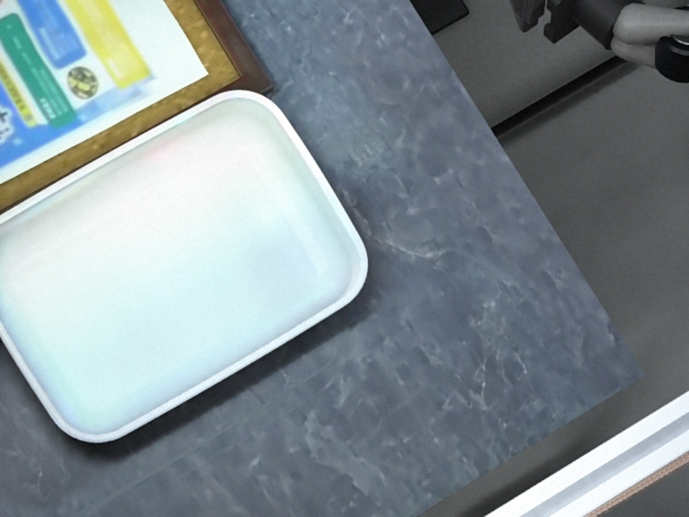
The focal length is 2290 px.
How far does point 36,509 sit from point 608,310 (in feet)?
3.75

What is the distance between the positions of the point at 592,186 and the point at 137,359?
1.08 meters

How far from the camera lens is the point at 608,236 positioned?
318.2cm

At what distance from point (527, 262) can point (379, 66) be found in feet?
0.84

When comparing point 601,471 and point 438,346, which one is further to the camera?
point 438,346

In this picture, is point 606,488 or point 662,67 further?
point 662,67

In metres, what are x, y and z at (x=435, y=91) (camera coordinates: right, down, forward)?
(0.096, -0.176, 2.401)

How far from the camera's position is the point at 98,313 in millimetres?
2291

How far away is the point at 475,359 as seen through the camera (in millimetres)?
2341

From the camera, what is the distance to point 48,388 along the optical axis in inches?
88.95

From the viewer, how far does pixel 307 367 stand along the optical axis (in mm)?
2316

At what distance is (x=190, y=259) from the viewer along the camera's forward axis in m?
2.32

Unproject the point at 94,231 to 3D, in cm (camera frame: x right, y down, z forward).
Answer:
(-25.3, -2.8, 231.0)

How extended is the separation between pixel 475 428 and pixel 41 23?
0.61m

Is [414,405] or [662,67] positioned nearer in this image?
[662,67]

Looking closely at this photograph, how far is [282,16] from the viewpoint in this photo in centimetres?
239.8

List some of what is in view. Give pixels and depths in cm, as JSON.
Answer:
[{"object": "white tray", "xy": [139, 266], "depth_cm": 230.8}]

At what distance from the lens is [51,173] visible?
231.0cm
